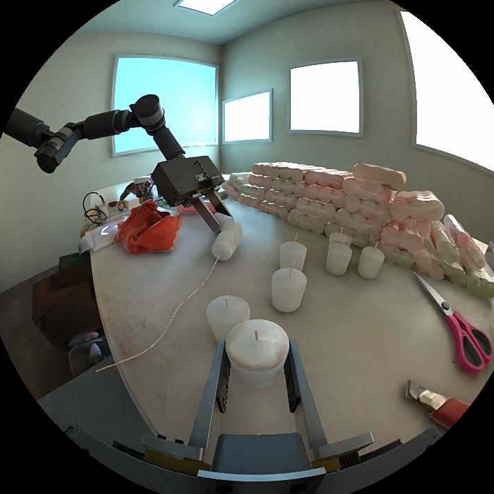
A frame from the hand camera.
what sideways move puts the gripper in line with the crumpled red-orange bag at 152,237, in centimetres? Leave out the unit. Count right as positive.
-18.5
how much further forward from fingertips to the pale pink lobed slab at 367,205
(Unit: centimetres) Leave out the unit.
22.1
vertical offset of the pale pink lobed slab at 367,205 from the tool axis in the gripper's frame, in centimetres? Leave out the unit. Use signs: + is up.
8.6
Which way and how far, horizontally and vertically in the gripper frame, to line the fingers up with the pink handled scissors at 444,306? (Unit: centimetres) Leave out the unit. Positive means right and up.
[26.7, -2.8]
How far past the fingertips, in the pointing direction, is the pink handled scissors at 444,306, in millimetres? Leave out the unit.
37
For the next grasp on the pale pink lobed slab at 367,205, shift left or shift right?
right
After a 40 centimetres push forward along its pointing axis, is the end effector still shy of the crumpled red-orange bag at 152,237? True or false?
False
